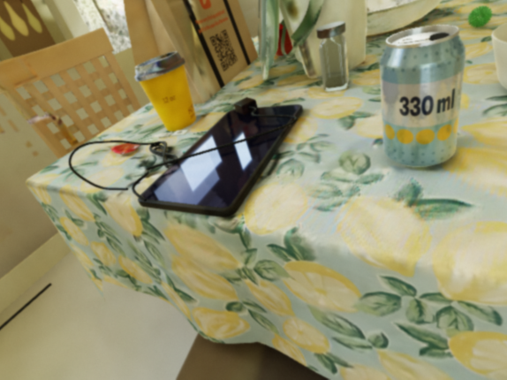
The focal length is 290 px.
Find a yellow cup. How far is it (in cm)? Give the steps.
Location: (175, 100)
Edge pixels: (155, 57), (181, 128)
Span in pixels = √((181 - 155)² + (128 - 57)²) = 76 px
True span ≈ 14.4 cm
Depth = focal length · true span / span in pixels = 290 · 14.4 / 76 = 54.9 cm
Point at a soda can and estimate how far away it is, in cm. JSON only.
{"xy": [436, 52], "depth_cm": 23.1}
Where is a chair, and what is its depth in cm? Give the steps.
Location: (88, 49)
Edge pixels: (19, 112), (119, 65)
Span in pixels = √((119 - 19)² + (112 - 65)²) = 110 px
True span ≈ 37.3 cm
Depth = focal length · true span / span in pixels = 290 · 37.3 / 110 = 98.3 cm
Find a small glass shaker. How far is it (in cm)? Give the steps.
Location: (333, 51)
Edge pixels: (331, 37), (337, 90)
Span in pixels = √((337 - 331)² + (90 - 37)²) = 53 px
True span ≈ 8.7 cm
Depth = focal length · true span / span in pixels = 290 · 8.7 / 53 = 47.6 cm
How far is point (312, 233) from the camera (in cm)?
26.1
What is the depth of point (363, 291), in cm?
25.7
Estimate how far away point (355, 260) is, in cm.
23.8
